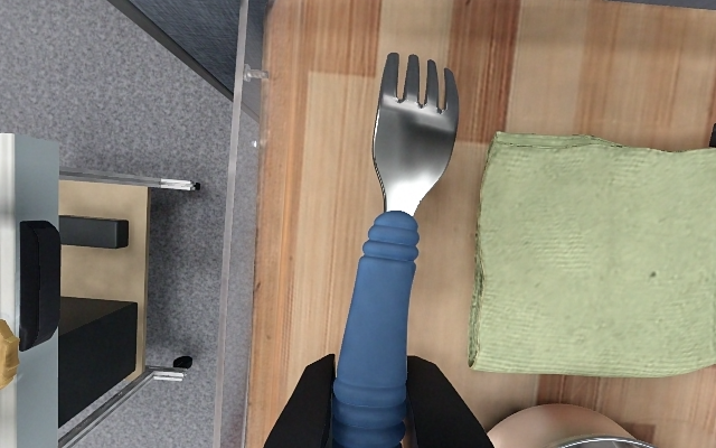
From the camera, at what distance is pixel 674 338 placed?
0.426 ft

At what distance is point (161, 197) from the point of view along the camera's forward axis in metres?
0.730

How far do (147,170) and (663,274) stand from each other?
0.894m

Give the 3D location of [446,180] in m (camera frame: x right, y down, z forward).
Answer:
(0.041, -0.020, 0.135)

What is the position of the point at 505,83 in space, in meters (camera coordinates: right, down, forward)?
(0.066, -0.063, 0.132)

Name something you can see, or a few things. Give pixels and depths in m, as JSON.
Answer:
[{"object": "blue-handled utensil", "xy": [370, 367], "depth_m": 0.085}, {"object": "green cloth", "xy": [619, 302], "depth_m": 0.128}]

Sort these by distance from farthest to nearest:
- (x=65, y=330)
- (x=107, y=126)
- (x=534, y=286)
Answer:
(x=107, y=126), (x=65, y=330), (x=534, y=286)

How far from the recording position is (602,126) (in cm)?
13.4

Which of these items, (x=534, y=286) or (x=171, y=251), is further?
(x=171, y=251)

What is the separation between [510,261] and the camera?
129 millimetres

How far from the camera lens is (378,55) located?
131mm

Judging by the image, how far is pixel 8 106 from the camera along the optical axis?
713 mm

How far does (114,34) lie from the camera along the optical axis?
703mm

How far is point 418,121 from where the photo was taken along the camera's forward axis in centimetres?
8.6

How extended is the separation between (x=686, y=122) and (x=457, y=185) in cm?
10.7

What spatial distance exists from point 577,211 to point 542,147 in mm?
32

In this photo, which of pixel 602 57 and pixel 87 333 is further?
pixel 87 333

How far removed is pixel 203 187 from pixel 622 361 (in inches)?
31.21
